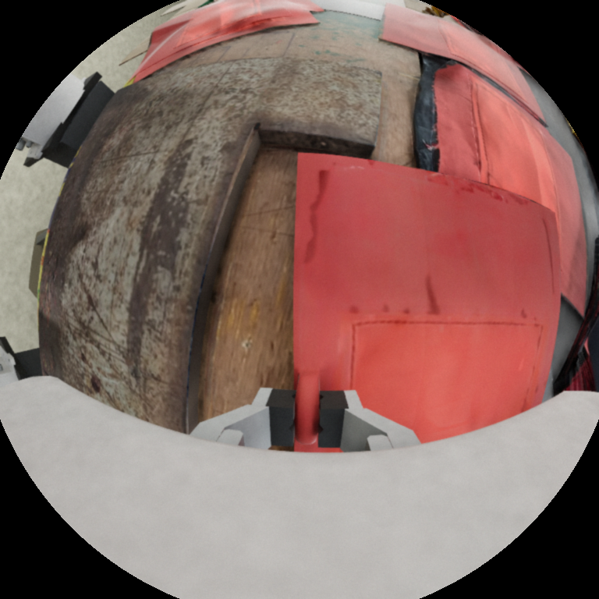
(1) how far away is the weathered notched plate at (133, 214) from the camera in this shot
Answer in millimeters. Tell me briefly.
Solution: The weathered notched plate at (133, 214) sits 110 millimeters from the camera.
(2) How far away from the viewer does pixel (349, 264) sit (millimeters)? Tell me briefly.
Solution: From where the picture was taken, pixel (349, 264) is about 102 millimeters away.
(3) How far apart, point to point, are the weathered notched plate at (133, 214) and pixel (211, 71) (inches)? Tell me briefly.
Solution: The weathered notched plate at (133, 214) and pixel (211, 71) sit about 5.7 inches from each other.
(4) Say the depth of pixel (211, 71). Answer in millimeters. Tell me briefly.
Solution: The estimated depth of pixel (211, 71) from the camera is 107 millimeters.
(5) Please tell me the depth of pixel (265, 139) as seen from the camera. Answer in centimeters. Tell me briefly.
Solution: Seen from the camera, pixel (265, 139) lies at a depth of 11.5 centimeters.
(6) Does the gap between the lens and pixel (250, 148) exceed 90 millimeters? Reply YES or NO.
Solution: YES
